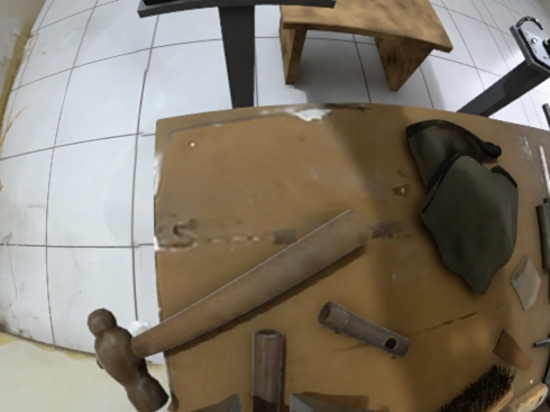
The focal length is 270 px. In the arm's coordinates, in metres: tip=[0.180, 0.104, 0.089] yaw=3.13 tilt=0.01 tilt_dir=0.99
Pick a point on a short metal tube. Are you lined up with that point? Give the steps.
Short metal tube: at (269, 402)
Spot straight below the gripper: (264, 395)
Gap right in the image ≈ 0.004 m
Gap up in the image ≈ -0.006 m
Image right, in the arm's axes = (cos(yaw), sin(yaw)) = (cos(3.13), sin(3.13)) = (-1.000, 0.012)
Image up, in the arm's axes = (-sin(yaw), cos(yaw)) = (-0.012, -1.000)
Move = gap right × image right + gap up × image up = 0.004 × (-1.000, 0.012) + (-0.006) × (-0.012, -1.000) = (-0.004, 0.006) m
New position = tip + move = (0.180, 0.104) + (-0.004, 0.006) = (0.176, 0.110) m
Length of the move = √((-0.004)² + 0.006²) = 0.007 m
Lined up (within 0.02 m)? 0.007 < 0.02, so yes
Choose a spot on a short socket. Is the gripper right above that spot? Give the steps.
Short socket: at (396, 345)
Spot straight below the gripper: (264, 395)
Gap right in the image ≈ 0.095 m
Gap up in the image ≈ 0.028 m
Image right, in the arm's axes = (cos(yaw), sin(yaw)) = (cos(3.13), sin(3.13)) = (-1.000, 0.012)
Image up, in the arm's axes = (-sin(yaw), cos(yaw)) = (-0.012, -1.000)
Move = gap right × image right + gap up × image up = 0.095 × (-1.000, 0.012) + 0.028 × (-0.012, -1.000) = (-0.095, -0.027) m
New position = tip + move = (0.180, 0.104) + (-0.095, -0.027) = (0.085, 0.077) m
Length of the move = √((-0.095)² + (-0.027)²) = 0.099 m
Lined up (within 0.02 m)? 0.099 ≥ 0.02, so no
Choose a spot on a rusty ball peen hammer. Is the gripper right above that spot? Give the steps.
Rusty ball peen hammer: at (327, 246)
Spot straight below the gripper: (264, 395)
Gap right in the image ≈ 0.038 m
Gap up in the image ≈ 0.100 m
Image right, in the arm's axes = (cos(yaw), sin(yaw)) = (cos(3.13), sin(3.13)) = (-1.000, 0.012)
Image up, in the arm's axes = (-sin(yaw), cos(yaw)) = (-0.012, -1.000)
Move = gap right × image right + gap up × image up = 0.038 × (-1.000, 0.012) + 0.100 × (-0.012, -1.000) = (-0.039, -0.100) m
New position = tip + move = (0.180, 0.104) + (-0.039, -0.100) = (0.141, 0.004) m
Length of the move = √((-0.039)² + (-0.100)²) = 0.107 m
Lined up (within 0.02 m)? 0.107 ≥ 0.02, so no
